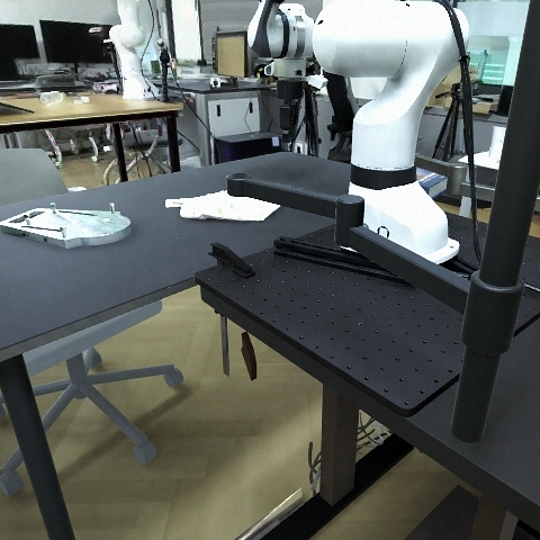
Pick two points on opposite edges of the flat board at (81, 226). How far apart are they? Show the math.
Real size ~ 28.1 cm
Edges: (0, 226), (131, 226)
Size in the image = 131 - 0 = 131 px
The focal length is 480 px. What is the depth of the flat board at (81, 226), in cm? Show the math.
Distance = focal length * real size / size in the image = 480 * 28.1 / 131 = 103.0 cm
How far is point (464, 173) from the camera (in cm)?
101.7
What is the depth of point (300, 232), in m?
1.095
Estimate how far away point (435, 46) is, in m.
0.733
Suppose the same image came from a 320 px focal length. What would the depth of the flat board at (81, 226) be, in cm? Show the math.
Distance = focal length * real size / size in the image = 320 * 28.1 / 131 = 68.6 cm
